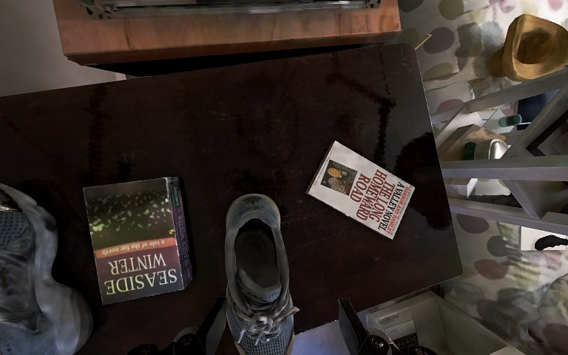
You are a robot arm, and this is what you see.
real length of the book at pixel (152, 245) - 16.6 cm
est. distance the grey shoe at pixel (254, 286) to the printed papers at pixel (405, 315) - 137.5 cm
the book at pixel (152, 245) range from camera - 25.8 cm
